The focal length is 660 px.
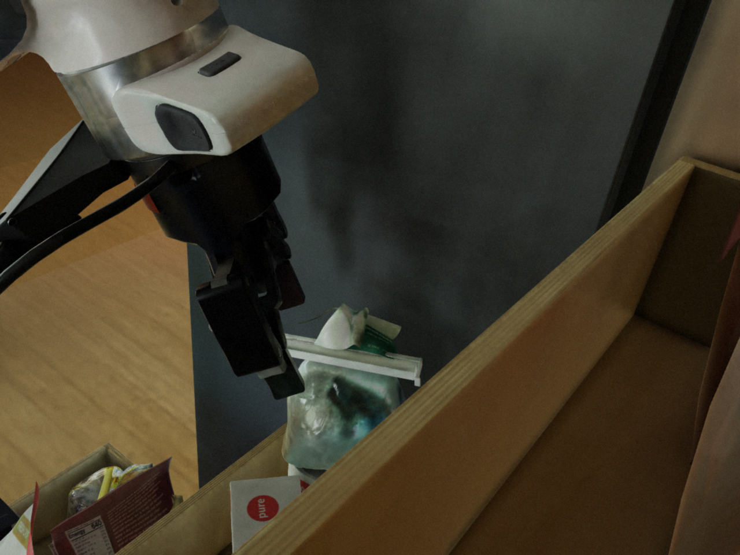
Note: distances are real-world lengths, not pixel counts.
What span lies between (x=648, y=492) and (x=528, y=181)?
0.197 meters

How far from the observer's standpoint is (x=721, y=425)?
7.09 inches

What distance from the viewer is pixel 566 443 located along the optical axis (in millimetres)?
271

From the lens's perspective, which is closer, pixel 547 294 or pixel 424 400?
pixel 424 400

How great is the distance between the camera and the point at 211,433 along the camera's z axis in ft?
2.577

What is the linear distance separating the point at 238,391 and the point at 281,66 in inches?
18.68

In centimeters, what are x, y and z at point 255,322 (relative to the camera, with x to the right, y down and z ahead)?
(-6.1, 2.4, 34.7)

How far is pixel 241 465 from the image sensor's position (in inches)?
20.56

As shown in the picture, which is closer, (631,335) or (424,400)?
(424,400)

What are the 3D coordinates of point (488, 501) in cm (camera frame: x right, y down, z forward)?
(4.5, 8.4, 24.6)

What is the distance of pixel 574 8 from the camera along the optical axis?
0.338 m

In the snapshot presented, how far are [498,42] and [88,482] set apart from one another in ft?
2.521

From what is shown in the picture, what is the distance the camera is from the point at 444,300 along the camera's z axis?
470mm

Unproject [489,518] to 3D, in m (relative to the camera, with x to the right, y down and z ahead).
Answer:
(0.043, 0.087, 0.235)

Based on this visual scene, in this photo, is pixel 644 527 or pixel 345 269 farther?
pixel 345 269

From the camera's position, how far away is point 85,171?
33.6 cm

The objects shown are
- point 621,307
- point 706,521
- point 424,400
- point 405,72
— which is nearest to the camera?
point 424,400

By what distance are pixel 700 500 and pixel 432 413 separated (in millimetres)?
97

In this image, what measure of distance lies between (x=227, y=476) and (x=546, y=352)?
36.4 cm

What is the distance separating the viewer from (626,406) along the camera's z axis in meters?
0.294

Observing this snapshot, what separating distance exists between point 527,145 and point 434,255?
0.109m

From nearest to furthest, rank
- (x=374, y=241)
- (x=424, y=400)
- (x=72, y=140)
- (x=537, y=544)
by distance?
(x=424, y=400) < (x=537, y=544) < (x=72, y=140) < (x=374, y=241)

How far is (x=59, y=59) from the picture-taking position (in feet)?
0.995
